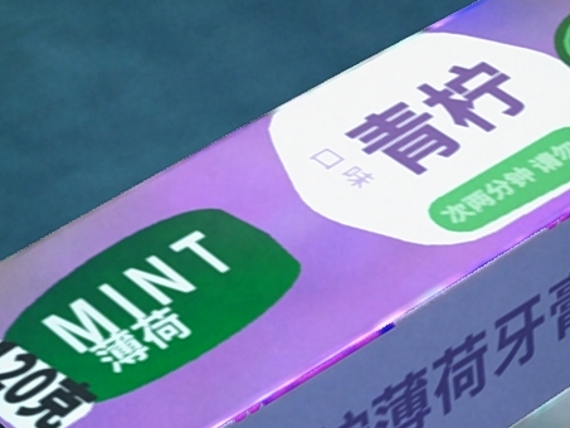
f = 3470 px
Input: depth of the spot at pixel column 167, row 194
Output: Close to 57.7 cm.
Input: Compute the norm of the vector from the spot at pixel column 272, row 212 to the spot at pixel column 544, row 101.
Output: Roughly 5.6 cm.
Input: how far the spot at pixel column 240, row 183 from the spot at pixel column 439, row 350
Output: About 4.5 cm, straight-line.
Input: Please tell me the depth of the spot at pixel column 544, row 101 as seen from the camera.
Output: I'd estimate 59.7 cm.
Input: Say how far the spot at pixel column 142, row 309 is from the spot at pixel column 167, row 194.
Output: The distance is about 2.9 cm.
Input: Is the gap between the camera and the spot at pixel column 142, row 309 smaller than 30 cm?
Output: no
Input: what depth is the spot at pixel column 272, row 212 at
Output: Close to 57.3 cm.
